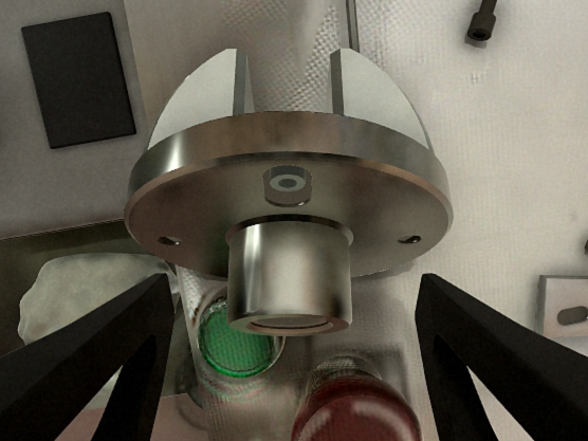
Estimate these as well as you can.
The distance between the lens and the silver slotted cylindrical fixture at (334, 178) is 3.3 inches.
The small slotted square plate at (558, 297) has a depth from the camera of 6.0 inches.
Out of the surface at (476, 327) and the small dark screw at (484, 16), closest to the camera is the surface at (476, 327).
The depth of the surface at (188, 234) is 4.3 inches.
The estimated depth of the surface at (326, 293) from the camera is 3.8 inches.
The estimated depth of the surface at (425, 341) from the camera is 4.0 inches.
